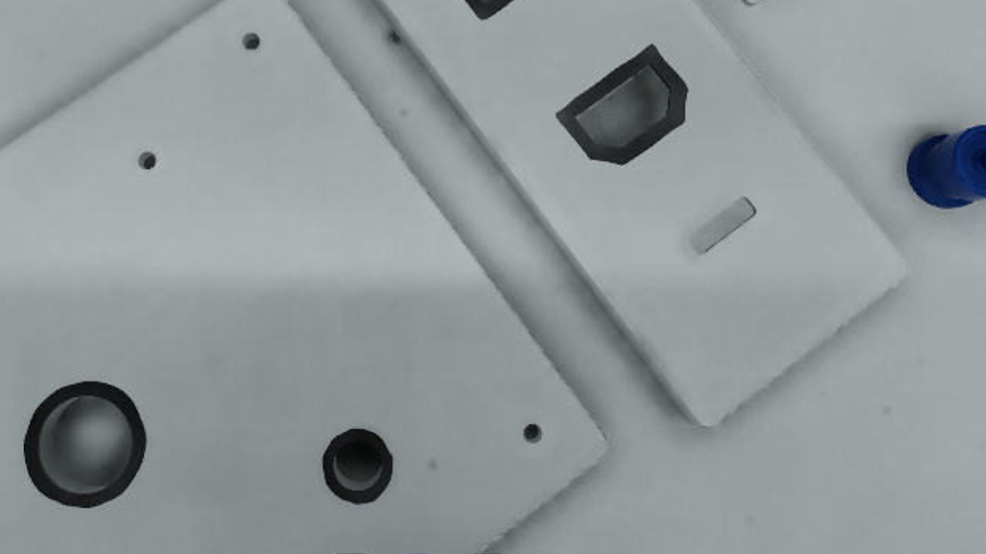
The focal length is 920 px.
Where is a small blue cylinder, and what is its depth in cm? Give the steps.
Position in the image: (939, 182)
Opposite edges: (959, 131), (975, 200)
Size in the image = √((975 − 959)² + (200 − 131)²) = 71 px
Actual size ≈ 1.3 cm
Depth = focal length × actual size / size in the image = 920 × 1.3 / 71 = 16.8 cm
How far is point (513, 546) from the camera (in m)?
0.172
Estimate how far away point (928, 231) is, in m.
0.182
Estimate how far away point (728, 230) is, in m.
0.175
